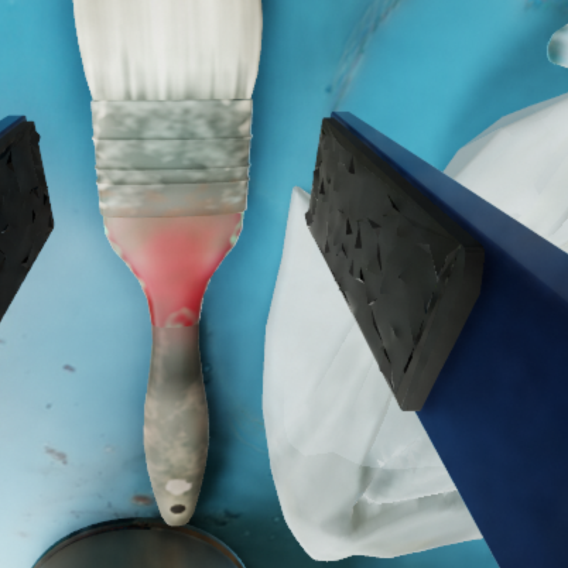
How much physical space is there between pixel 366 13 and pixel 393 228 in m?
0.086

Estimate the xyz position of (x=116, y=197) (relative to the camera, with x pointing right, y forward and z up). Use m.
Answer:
(-0.046, 0.103, 0.024)

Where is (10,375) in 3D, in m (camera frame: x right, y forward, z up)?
(-0.099, 0.134, -0.033)

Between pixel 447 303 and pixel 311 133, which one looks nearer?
pixel 447 303

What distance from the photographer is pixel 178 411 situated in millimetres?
147

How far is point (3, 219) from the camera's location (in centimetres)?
5.9

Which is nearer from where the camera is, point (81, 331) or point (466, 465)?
point (466, 465)

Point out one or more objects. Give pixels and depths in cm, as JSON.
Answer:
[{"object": "paintbrush", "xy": [184, 175], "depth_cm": 10.5}]

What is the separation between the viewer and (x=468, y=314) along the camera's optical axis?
0.050 meters

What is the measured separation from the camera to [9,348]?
0.129 m

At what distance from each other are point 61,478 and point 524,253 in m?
0.185

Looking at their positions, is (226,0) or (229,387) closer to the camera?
(226,0)

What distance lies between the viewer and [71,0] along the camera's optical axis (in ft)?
0.284

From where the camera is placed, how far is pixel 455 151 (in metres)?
0.143

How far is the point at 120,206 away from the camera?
0.104 m

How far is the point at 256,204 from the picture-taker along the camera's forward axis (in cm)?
13.1

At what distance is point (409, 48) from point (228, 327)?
0.104 meters

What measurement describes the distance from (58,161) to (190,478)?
0.128m
